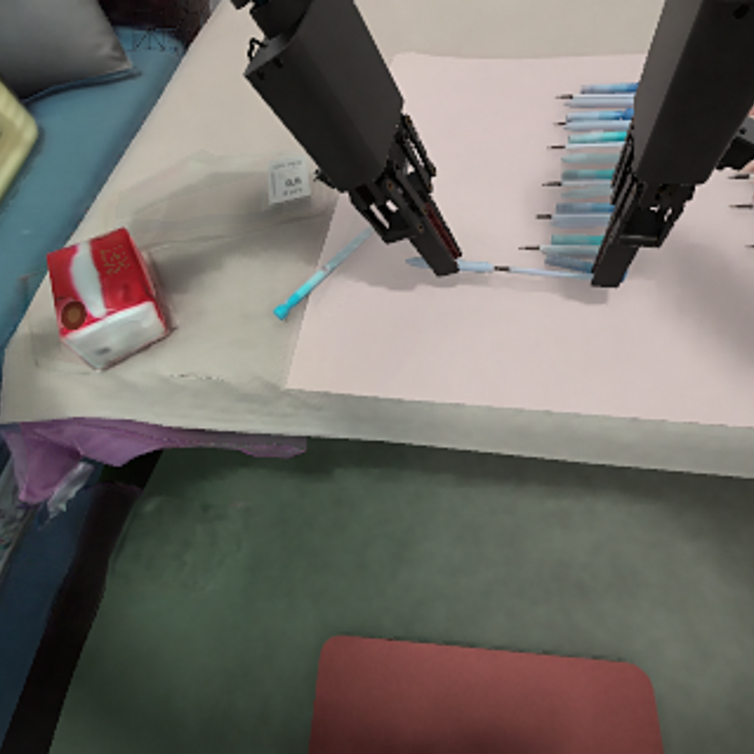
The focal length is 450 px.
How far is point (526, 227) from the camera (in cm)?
48.6
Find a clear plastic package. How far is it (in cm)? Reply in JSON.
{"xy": [199, 203], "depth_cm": 52.7}
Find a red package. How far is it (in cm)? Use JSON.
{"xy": [100, 333], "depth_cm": 42.4}
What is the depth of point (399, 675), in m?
0.66
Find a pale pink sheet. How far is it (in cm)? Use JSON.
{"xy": [696, 286], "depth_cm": 42.5}
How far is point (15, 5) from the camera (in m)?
0.64
